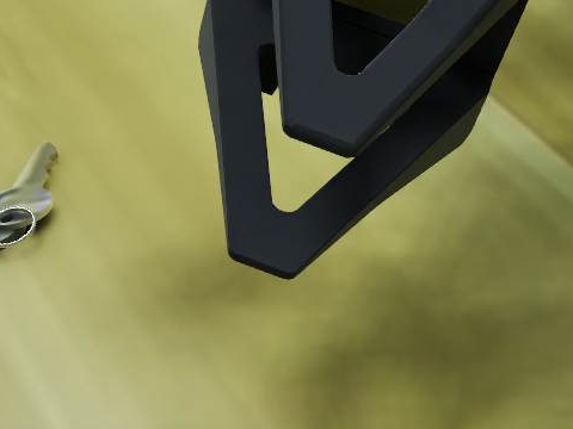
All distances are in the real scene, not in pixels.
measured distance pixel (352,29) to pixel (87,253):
16 cm
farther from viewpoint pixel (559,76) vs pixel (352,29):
pixel (559,76)
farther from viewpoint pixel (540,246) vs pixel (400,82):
pixel (540,246)
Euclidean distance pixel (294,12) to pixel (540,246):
18 cm
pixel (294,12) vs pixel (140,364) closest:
pixel (294,12)
